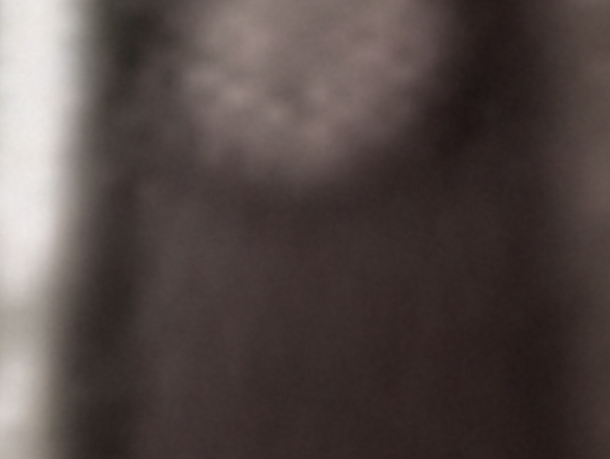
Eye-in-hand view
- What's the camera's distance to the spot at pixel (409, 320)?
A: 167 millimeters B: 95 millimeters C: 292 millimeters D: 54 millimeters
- D
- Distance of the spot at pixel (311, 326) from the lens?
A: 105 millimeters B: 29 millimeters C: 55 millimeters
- C
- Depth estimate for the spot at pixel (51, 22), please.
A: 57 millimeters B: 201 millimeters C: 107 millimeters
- A
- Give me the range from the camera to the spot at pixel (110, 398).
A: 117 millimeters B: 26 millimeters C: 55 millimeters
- C
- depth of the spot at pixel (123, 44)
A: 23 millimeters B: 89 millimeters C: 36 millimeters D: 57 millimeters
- D
